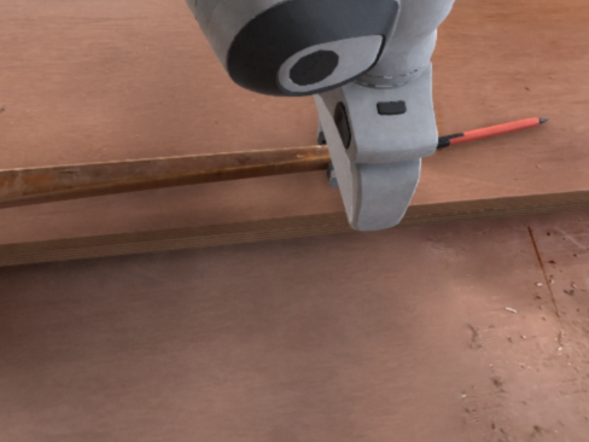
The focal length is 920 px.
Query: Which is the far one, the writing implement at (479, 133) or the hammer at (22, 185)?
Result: writing implement
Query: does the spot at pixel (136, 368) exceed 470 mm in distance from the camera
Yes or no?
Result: Yes
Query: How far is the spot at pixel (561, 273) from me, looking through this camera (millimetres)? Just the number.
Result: 841
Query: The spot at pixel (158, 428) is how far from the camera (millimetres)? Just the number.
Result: 717
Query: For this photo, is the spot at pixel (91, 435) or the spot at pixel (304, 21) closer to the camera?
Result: spot at pixel (304, 21)
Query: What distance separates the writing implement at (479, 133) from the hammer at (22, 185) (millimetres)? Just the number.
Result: 404
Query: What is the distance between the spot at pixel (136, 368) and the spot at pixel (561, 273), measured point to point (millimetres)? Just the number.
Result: 390
